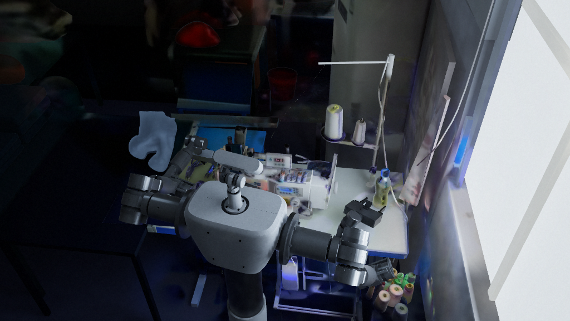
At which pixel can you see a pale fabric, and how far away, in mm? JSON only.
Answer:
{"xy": [152, 129], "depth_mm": 2839}

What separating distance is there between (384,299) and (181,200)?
1.064 metres

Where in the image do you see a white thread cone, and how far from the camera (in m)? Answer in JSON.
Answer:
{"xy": [332, 115], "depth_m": 2.304}

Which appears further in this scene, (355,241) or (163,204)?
(163,204)

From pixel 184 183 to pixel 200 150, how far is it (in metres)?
0.376

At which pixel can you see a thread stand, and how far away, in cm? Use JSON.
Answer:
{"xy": [384, 100], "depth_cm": 220.8}

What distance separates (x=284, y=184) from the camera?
2.264 metres

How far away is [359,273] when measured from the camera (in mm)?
1461

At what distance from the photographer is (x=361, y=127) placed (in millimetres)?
2315

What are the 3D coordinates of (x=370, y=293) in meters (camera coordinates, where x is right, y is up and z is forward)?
(0.394, -0.615, 2.154)

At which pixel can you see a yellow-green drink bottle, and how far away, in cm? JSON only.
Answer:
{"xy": [378, 201], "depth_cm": 239.1}

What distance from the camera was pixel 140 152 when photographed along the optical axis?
9.108ft

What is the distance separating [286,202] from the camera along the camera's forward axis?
2340 mm

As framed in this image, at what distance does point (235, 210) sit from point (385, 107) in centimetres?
105.8

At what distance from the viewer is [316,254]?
1.482 m

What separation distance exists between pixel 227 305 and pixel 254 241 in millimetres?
568

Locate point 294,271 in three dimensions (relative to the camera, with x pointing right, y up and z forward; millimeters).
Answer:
(49, -557, 2351)

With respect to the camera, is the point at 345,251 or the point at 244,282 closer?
the point at 345,251

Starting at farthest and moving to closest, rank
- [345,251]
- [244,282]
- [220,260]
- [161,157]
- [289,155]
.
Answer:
1. [161,157]
2. [289,155]
3. [244,282]
4. [220,260]
5. [345,251]

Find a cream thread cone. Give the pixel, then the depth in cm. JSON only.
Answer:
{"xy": [384, 300], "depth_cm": 208.0}

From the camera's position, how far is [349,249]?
1454 mm

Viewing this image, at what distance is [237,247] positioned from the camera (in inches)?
58.99
